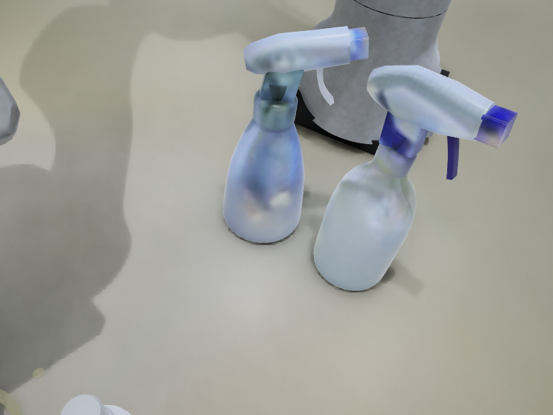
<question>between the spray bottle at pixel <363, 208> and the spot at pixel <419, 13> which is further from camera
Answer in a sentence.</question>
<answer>Comparing the spray bottle at pixel <363, 208> with the spot at pixel <419, 13>, the object at greater depth is the spot at pixel <419, 13>.</answer>
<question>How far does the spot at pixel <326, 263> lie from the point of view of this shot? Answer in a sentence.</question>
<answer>Looking through the camera, the spot at pixel <326, 263> is about 39 cm away.</answer>
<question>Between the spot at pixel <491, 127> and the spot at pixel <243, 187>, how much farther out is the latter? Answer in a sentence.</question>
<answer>The distance from the camera to the spot at pixel <243, 187> exceeds that to the spot at pixel <491, 127> by 12 cm.</answer>
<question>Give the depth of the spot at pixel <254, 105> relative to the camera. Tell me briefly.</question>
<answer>The spot at pixel <254, 105> sits 34 cm from the camera.</answer>
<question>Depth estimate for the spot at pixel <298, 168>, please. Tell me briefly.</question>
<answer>The spot at pixel <298, 168> sits 38 cm from the camera.</answer>
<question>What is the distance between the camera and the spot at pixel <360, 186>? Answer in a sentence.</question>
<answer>In this image, the depth of the spot at pixel <360, 186> is roughly 33 cm.</answer>
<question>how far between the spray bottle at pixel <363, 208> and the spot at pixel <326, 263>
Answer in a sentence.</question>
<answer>From the spray bottle at pixel <363, 208> to the spot at pixel <326, 263> it is 8 cm.</answer>
